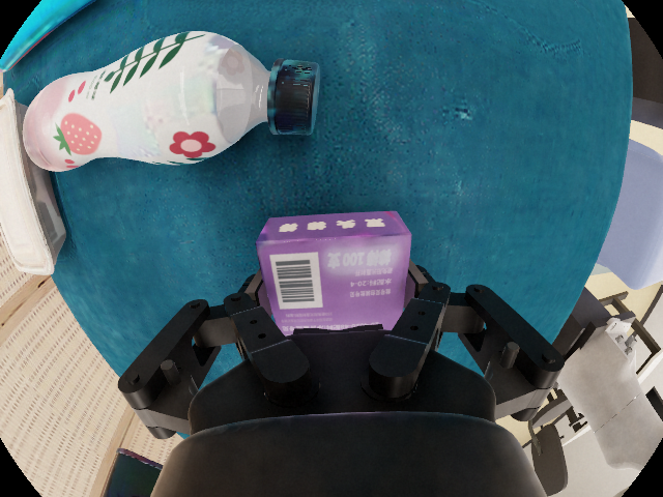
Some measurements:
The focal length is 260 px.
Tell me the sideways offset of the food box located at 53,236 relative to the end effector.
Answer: 27.6 centimeters to the left
